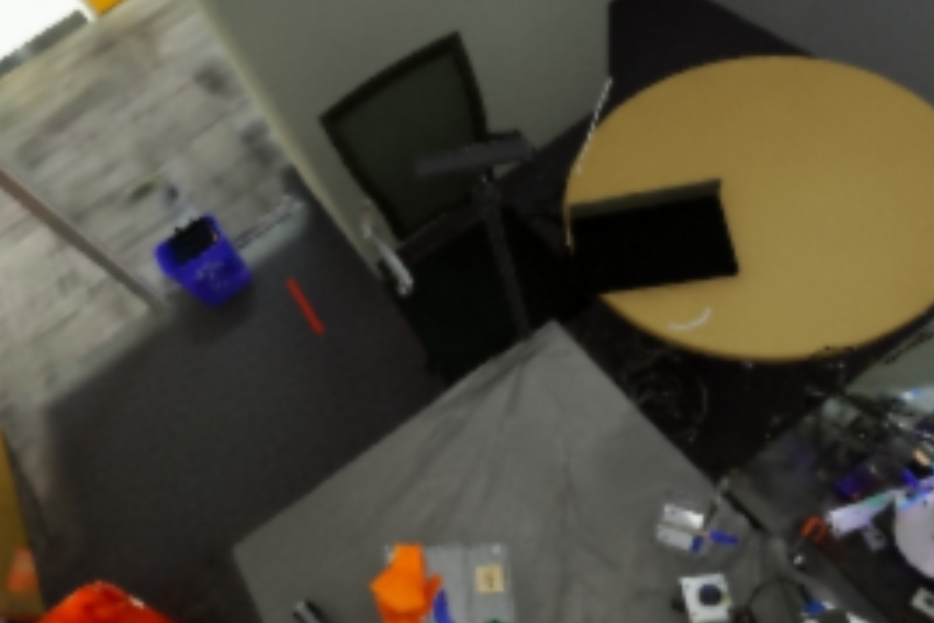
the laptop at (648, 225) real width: 0.4 m.
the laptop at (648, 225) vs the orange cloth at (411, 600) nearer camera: The orange cloth.
